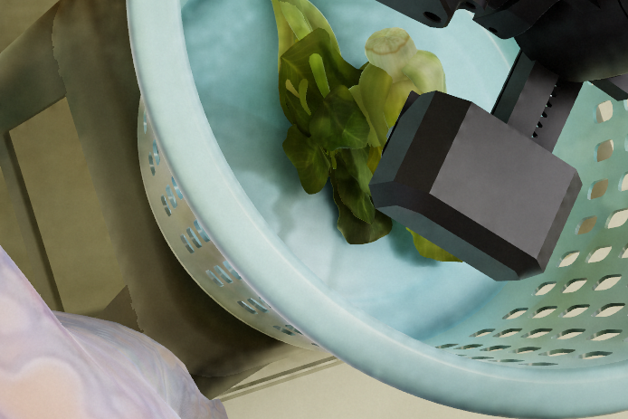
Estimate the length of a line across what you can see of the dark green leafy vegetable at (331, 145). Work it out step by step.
Physical span ≈ 11.2 cm
Edges: (311, 2), (345, 238)
Apparent span = √((345 − 311)² + (238 − 2)²) = 238 px
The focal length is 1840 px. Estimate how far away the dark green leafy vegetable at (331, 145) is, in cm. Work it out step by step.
Distance = focal length × physical span ÷ apparent span = 1840 × 11.2 ÷ 238 = 86.6 cm
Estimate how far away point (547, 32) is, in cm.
58.2
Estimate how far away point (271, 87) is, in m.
0.86
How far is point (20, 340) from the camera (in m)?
0.51
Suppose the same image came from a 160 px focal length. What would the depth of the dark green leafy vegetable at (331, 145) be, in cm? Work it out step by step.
Distance = focal length × physical span ÷ apparent span = 160 × 11.2 ÷ 238 = 7.5 cm
